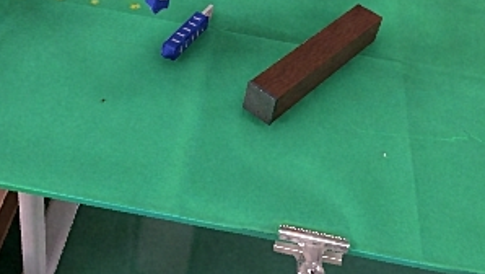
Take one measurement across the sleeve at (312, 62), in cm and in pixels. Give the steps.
True size ~ 6.0 cm
Endpoints: (299, 45), (326, 79)
Size in the image = sqrt((326 - 299)**2 + (79 - 45)**2) = 43 px
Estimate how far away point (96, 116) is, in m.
0.844
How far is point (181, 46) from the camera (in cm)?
93.9
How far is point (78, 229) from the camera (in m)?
1.534
